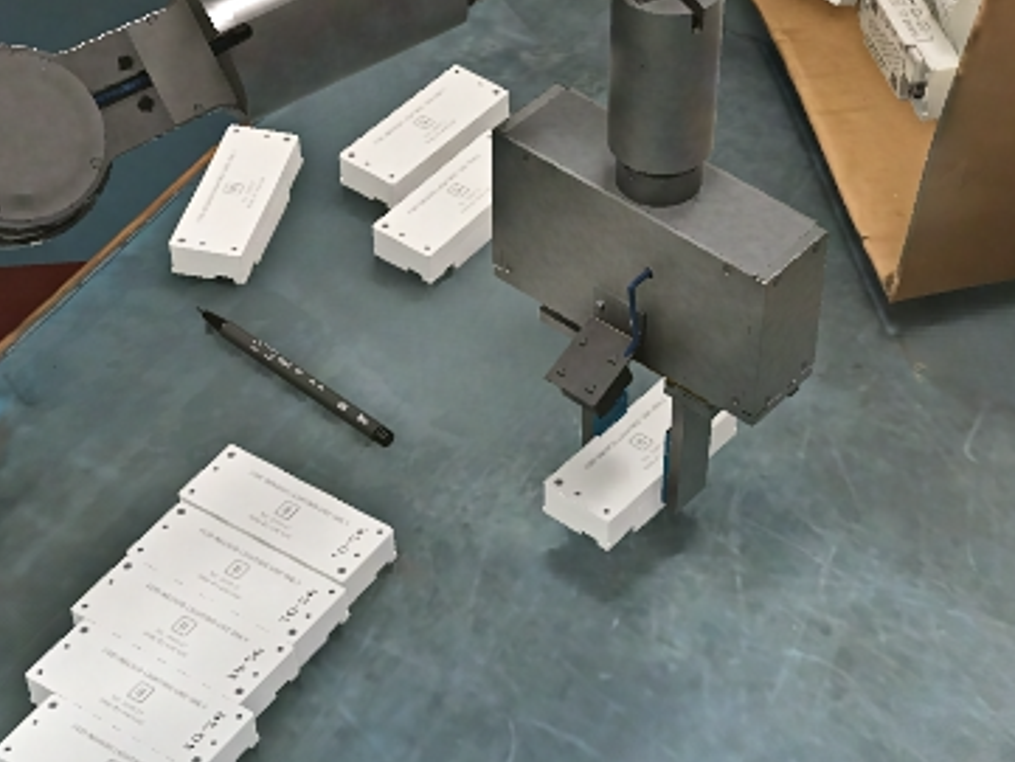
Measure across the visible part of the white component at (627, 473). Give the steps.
True span ≈ 4.3 cm
Endpoints: (596, 437), (658, 508)
Apparent span = sqrt((658 - 596)^2 + (508 - 437)^2) = 94 px
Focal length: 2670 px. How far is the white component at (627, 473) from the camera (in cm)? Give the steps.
Distance from the camera = focal length * true span / apparent span = 2670 * 4.3 / 94 = 122.1 cm
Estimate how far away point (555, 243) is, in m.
1.130
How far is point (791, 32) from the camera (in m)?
1.485
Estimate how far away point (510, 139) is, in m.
1.110
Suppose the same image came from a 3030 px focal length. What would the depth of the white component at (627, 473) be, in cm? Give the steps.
Distance from the camera = focal length * true span / apparent span = 3030 * 4.3 / 94 = 138.6 cm
